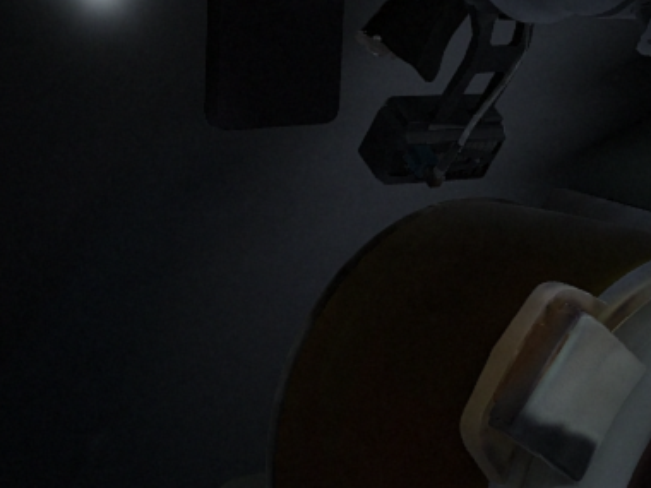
i need the depth for the point at (352,368)
Tell me briefly.
Answer:
Around 899 mm.
How far does the point at (334,386) lie from the point of view of this shot? Tell me briefly.
Answer:
It's 905 mm away.
Camera distance of the point at (358,314)? Tell me briefly.
Answer:
It's 917 mm away.
What depth would a depth sensor at the camera report for the point at (319,471)? Tell me briefly.
Answer:
It's about 905 mm away.
Is the point at (513,367) out past 400 mm from the camera?
Answer:
Yes.
